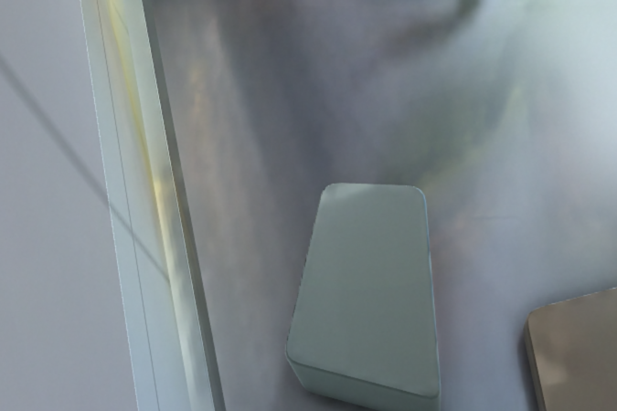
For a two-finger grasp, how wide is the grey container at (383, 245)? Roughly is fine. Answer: 8 centimeters
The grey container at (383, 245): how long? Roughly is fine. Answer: 13 centimeters
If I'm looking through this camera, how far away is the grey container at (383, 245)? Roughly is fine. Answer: 51 centimeters
